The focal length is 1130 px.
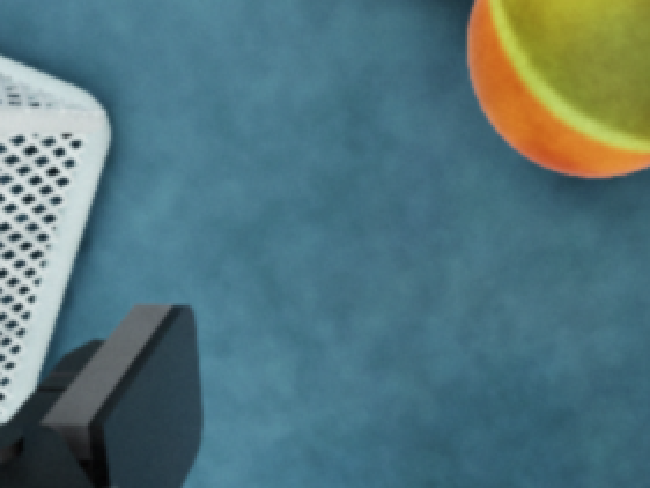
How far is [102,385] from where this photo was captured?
0.129m

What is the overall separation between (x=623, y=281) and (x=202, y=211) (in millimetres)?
95

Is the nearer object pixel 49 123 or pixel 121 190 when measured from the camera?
pixel 49 123

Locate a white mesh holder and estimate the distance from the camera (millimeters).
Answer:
(93, 130), 246 millimeters

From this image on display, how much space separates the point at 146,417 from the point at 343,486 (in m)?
0.148

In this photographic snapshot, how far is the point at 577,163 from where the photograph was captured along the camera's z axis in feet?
0.647

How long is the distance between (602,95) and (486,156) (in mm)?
58

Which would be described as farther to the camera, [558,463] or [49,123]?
[558,463]

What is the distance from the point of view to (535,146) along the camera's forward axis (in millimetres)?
198

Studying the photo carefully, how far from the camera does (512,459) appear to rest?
26.5 centimetres

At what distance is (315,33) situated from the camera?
239 mm

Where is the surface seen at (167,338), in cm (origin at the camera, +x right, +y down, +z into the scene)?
(-1.9, 1.2, 14.3)

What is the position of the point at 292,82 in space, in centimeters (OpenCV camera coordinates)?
(-0.6, -3.4, 24.3)

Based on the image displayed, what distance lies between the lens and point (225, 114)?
0.813ft

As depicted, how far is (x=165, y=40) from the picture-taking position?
0.245 metres

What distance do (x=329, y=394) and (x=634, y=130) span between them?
0.109 meters

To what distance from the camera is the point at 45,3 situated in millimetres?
246
